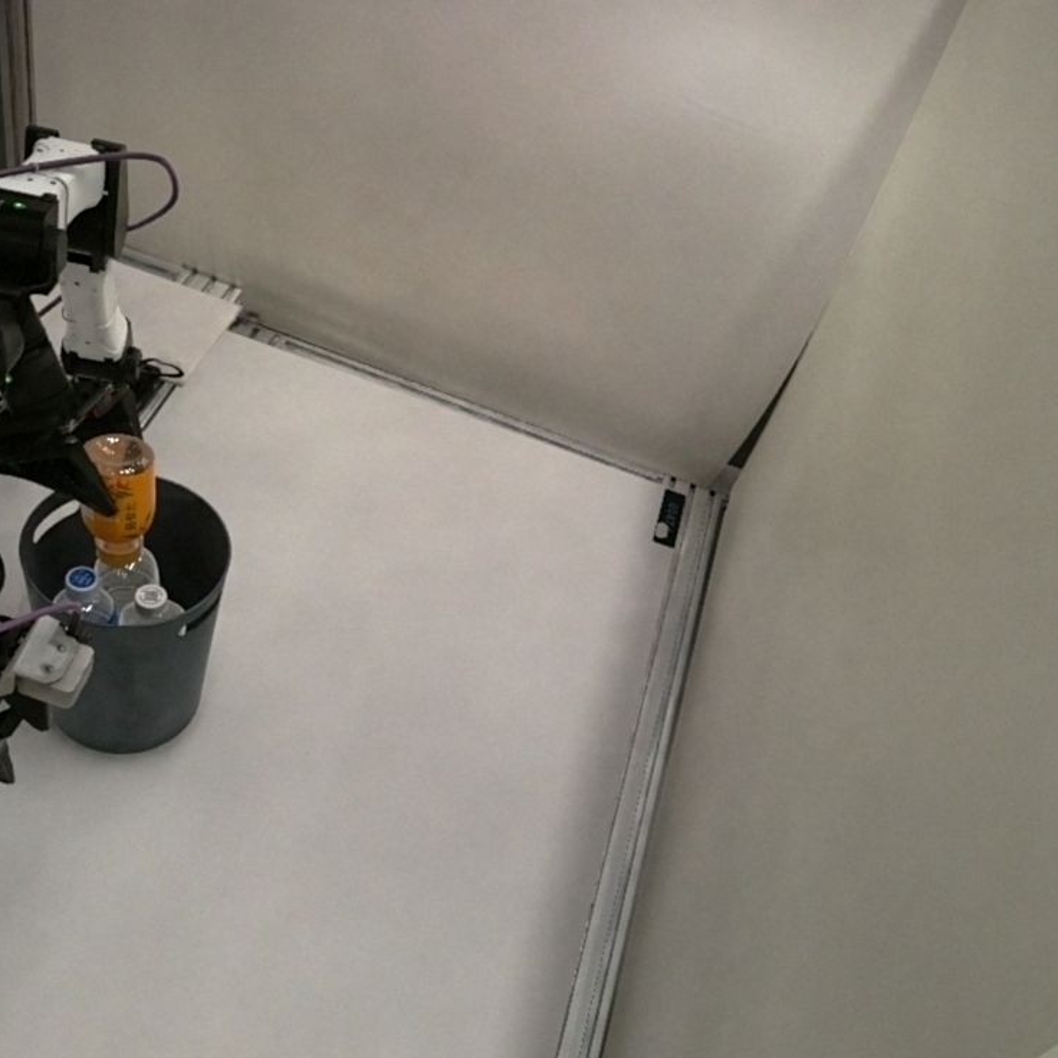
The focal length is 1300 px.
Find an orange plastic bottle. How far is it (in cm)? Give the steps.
Location: (128, 459)
Edges: (117, 434), (117, 557)
Span in the image = 557 - 434 = 123 px
Actual span ≈ 11.6 cm
Distance from the camera = focal length * actual span / span in the image = 1300 * 11.6 / 123 = 122.6 cm
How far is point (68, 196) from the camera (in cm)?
115.0
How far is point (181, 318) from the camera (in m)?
1.807
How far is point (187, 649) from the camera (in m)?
1.255
